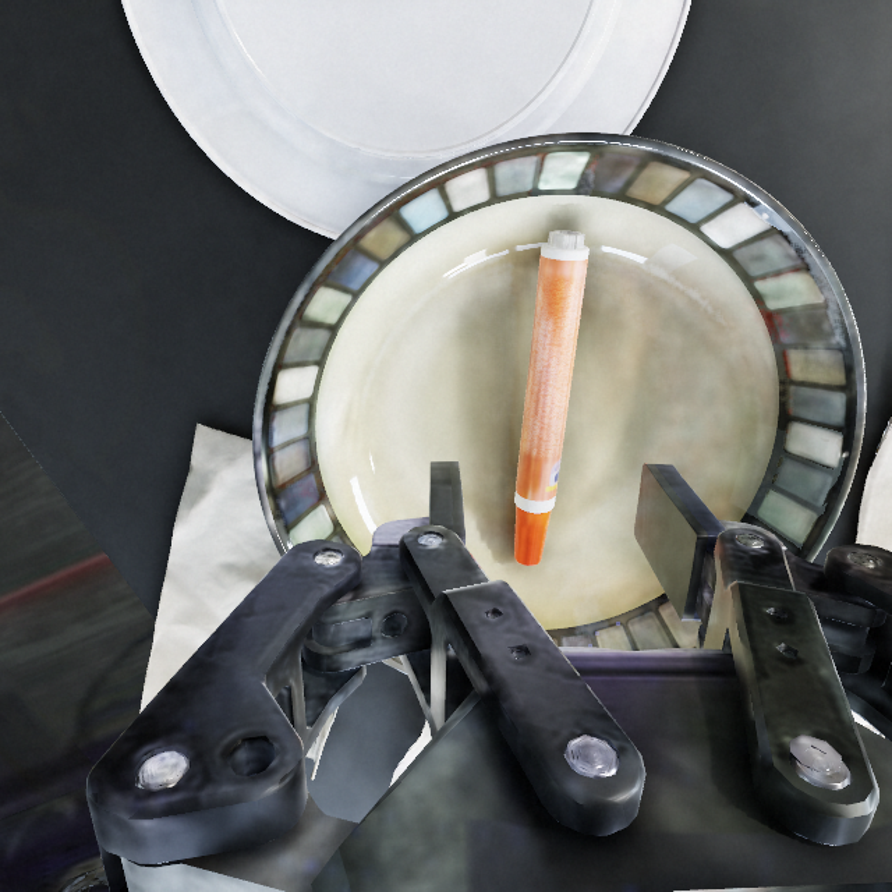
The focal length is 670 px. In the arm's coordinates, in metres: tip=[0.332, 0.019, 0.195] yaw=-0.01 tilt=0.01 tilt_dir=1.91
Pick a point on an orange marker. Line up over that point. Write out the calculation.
Orange marker: at (548, 431)
Going straight down, the gripper lands at: (507, 384)
Error right in the picture ≈ 0.013 m
Error up in the picture ≈ -0.011 m
Picture right, in the arm's axes = (cos(yaw), sin(yaw)) = (cos(-0.01), sin(-0.01)) = (1.000, -0.010)
Picture up, in the arm's axes = (-sin(yaw), cos(yaw)) = (0.010, 1.000)
Move = error right × picture right + error up × picture up = 0.013 × (1.000, -0.010) + (-0.011) × (0.010, 1.000) = (0.013, -0.011) m
New position = tip + move = (0.332, 0.019) + (0.013, -0.011) = (0.345, 0.008) m
Distance to move = √(0.013² + (-0.011)²) = 0.017 m
Lined up to begin with (within 0.02 m)? 0.017 < 0.02, so yes
